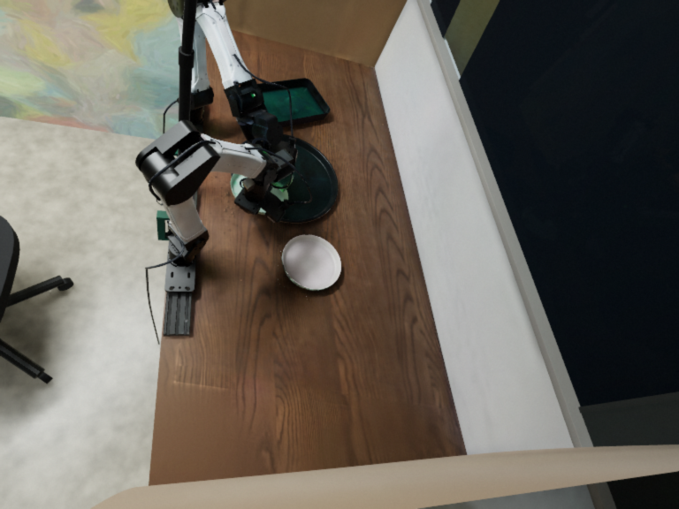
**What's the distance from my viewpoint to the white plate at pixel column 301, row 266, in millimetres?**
Its depth is about 1153mm.

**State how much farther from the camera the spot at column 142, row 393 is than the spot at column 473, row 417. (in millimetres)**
Estimated 449mm.

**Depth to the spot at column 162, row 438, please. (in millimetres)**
845mm.

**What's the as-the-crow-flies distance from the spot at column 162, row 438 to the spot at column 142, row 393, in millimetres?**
Around 778mm.

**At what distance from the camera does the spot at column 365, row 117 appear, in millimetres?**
Its depth is about 1597mm.

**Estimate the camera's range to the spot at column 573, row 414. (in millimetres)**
It's about 799mm away.

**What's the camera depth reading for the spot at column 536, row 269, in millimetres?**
It's about 938mm away.

